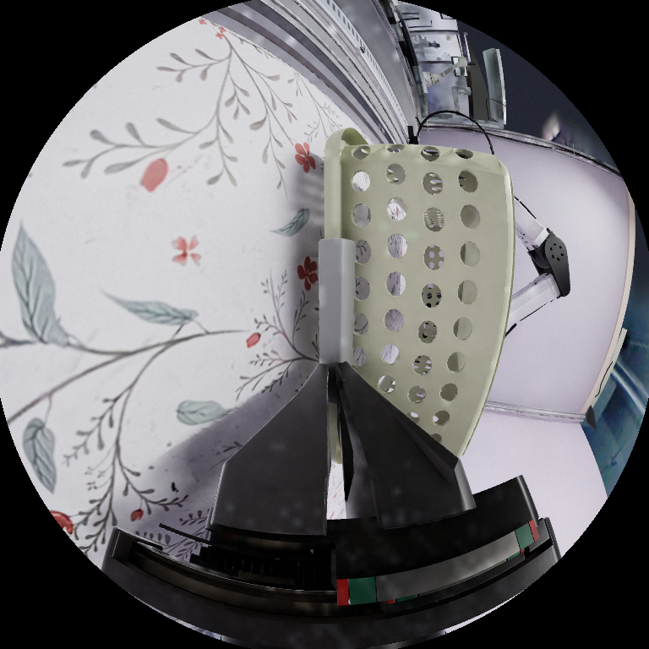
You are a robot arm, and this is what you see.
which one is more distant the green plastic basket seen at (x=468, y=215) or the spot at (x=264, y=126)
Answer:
the green plastic basket seen at (x=468, y=215)
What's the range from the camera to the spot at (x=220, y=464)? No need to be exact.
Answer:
approx. 3 inches
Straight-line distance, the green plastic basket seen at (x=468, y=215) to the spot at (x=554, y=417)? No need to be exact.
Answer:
approx. 41 inches
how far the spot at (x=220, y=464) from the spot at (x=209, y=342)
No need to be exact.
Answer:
approx. 2 inches
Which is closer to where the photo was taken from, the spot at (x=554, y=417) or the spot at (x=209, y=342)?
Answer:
the spot at (x=209, y=342)
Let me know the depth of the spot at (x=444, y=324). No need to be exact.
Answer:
approx. 3 inches
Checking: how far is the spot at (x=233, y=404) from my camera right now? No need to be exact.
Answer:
approx. 3 inches
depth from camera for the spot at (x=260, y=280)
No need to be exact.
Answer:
approx. 4 inches
